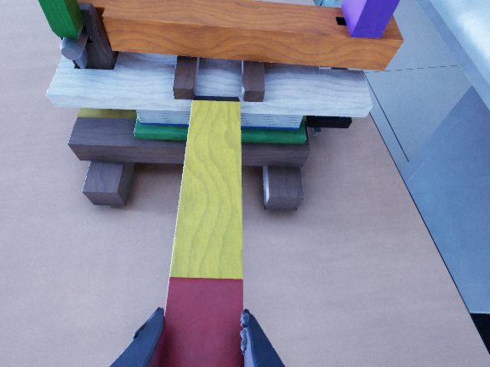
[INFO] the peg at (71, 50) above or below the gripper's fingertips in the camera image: Above.
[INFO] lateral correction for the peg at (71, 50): Left: 7 centimetres.
